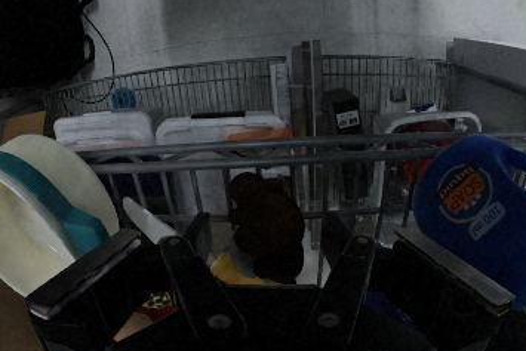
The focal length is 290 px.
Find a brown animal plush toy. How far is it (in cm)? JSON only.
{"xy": [261, 255], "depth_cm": 13.0}
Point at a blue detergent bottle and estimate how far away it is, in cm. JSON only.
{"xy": [464, 188], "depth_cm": 11.7}
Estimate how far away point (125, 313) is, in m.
0.092
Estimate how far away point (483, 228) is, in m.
0.098
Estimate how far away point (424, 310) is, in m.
0.083
